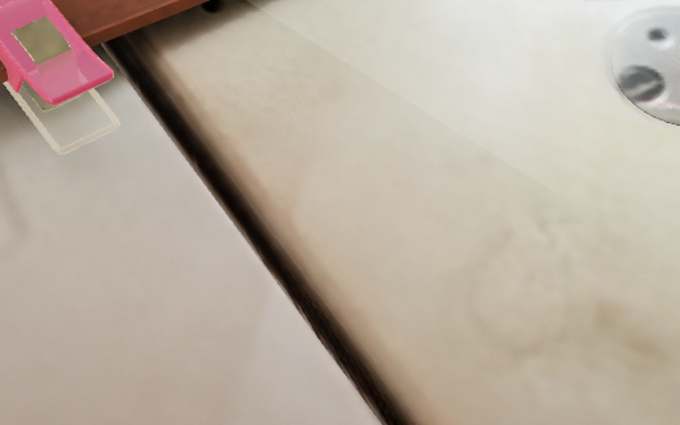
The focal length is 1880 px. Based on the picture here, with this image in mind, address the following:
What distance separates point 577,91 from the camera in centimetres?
29.6

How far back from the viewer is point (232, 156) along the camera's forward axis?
0.934 ft

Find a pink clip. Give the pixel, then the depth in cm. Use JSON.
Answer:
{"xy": [65, 113], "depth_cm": 27.8}

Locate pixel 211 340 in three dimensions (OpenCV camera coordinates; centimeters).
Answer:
(-1.8, 1.8, 26.8)

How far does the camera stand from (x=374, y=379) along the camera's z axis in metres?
0.266

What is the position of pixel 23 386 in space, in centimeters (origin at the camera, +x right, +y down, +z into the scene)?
(-4.4, 2.4, 26.2)

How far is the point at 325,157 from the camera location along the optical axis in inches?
11.24

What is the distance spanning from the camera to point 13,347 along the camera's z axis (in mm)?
265

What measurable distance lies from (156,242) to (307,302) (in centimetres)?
2.4

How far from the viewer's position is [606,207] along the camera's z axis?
0.930ft

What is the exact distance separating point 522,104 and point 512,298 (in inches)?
1.43

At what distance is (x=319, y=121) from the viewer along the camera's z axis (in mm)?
290

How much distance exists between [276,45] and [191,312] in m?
0.051

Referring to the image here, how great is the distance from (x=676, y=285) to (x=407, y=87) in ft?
0.171

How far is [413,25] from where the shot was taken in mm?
302
